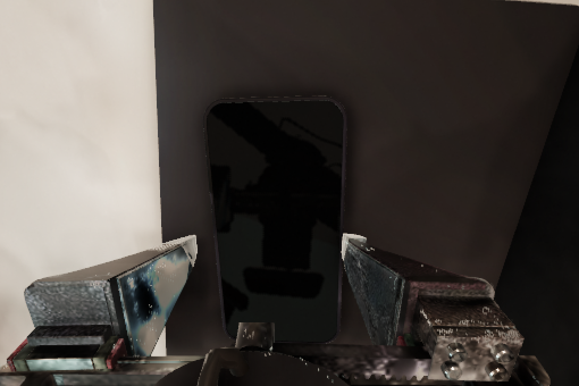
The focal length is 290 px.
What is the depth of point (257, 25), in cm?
15.7
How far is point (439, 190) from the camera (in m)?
0.176
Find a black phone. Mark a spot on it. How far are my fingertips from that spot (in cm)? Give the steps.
Where the fingertips would meet: at (270, 242), depth ≈ 17.7 cm
Black phone: at (291, 253), depth ≈ 18.4 cm
Forward = object depth − fingertip depth = 18.4 − 17.7 = 0.7 cm
Right of the fingertips ≈ 1.3 cm
Down from the fingertips ≈ 0.9 cm
Straight-line distance = √(forward² + right² + down²) = √(0.7² + 1.3² + 0.9²) = 1.7 cm
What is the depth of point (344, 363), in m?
0.088
